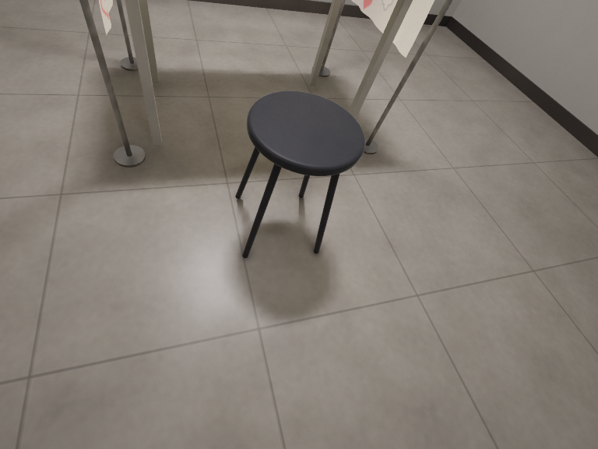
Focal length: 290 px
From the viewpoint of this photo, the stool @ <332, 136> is 2.5 feet away.
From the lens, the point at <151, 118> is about 3.6 feet away.
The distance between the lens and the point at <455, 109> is 6.6 feet.
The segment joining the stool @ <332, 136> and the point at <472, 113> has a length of 5.6 feet.
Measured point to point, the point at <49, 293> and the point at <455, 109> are 7.7 feet apart.
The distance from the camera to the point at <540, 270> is 4.4 feet.
